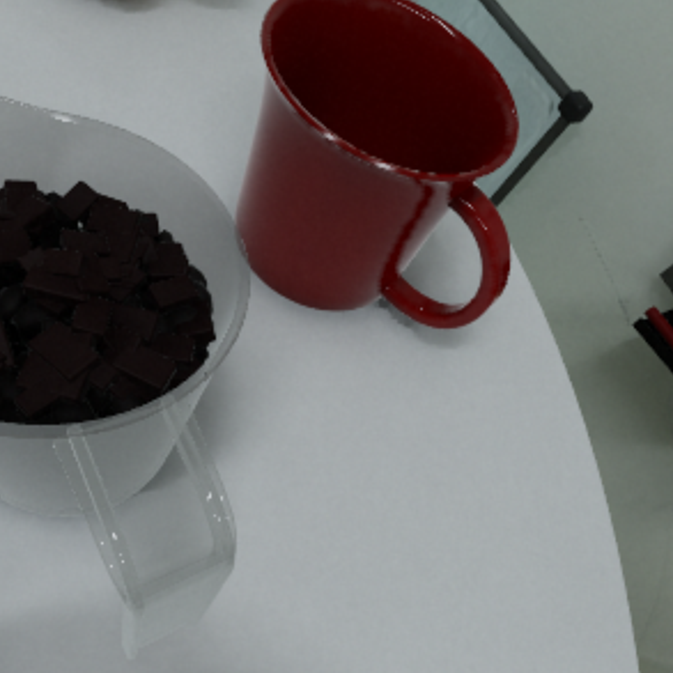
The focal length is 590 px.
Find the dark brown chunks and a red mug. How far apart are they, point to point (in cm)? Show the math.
Dark brown chunks: at (138, 364), depth ~ 12.9 cm
Red mug: at (354, 63), depth ~ 22.8 cm
Difference across the image ~ 13.3 cm
Depth difference = 22.8 - 12.9 = 9.9 cm
Total distance = sqrt(difference across the image**2 + depth difference**2) = sqrt(13.3**2 + 9.9**2) = 16.6 cm
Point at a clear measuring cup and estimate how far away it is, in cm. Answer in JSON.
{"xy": [157, 566], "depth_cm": 10.2}
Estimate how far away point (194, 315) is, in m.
0.144
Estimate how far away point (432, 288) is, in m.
0.273
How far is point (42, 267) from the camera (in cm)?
13.0
